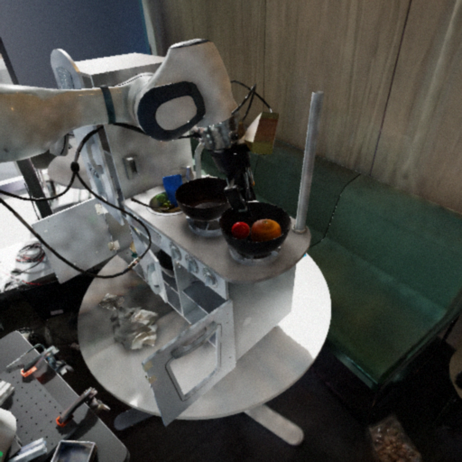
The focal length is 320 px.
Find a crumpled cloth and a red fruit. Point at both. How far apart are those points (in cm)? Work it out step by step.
Crumpled cloth: pixel (123, 321), depth ≈ 114.3 cm
Red fruit: pixel (242, 233), depth ≈ 79.3 cm
Gap across the image ≈ 51.6 cm
Depth gap = 114.3 - 79.3 = 35.0 cm
Straight-line distance = √(gap across the image² + depth gap²) = √(51.6² + 35.0²) = 62.4 cm
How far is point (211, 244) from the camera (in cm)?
85.5
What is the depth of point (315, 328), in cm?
116.0
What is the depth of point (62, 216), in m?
1.197
